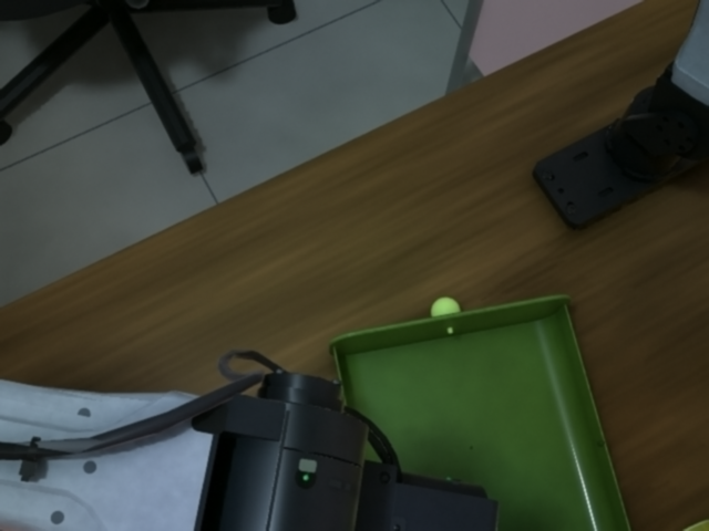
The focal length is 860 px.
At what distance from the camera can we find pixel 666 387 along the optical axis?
0.73m

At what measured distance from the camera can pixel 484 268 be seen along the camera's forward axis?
2.497 ft

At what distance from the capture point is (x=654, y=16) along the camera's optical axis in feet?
2.82

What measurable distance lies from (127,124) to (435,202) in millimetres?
1007

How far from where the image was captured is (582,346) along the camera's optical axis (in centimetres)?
73.9

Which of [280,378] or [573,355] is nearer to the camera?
[280,378]

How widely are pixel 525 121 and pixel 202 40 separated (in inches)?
41.11

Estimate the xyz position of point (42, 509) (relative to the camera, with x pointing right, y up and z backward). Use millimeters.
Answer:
(-100, -78, -275)

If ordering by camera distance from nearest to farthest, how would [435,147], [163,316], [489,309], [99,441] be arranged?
[99,441] < [489,309] < [163,316] < [435,147]

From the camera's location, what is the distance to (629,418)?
0.72m

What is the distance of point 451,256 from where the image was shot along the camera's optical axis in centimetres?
76.4

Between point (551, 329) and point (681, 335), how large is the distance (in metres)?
0.12

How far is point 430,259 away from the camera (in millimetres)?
762

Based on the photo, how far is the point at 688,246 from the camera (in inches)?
30.52

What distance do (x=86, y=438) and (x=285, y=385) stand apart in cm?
8.0

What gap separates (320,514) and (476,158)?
54.5 cm

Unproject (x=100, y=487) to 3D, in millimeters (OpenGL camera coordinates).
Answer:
(-83, -73, -281)

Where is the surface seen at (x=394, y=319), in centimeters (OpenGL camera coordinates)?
(3.5, -4.6, -74.2)

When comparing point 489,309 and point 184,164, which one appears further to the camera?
point 184,164

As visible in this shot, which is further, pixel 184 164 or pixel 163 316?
pixel 184 164

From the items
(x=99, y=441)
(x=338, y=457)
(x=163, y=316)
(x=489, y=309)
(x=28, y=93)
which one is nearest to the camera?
(x=99, y=441)

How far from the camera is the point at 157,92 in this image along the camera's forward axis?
5.022ft

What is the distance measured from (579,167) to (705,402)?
230mm
